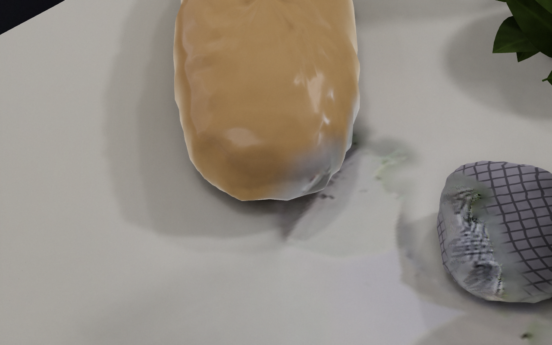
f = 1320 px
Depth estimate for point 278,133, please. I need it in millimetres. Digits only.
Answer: 651
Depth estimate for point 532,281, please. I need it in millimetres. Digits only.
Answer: 601
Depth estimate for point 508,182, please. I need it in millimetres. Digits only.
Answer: 631
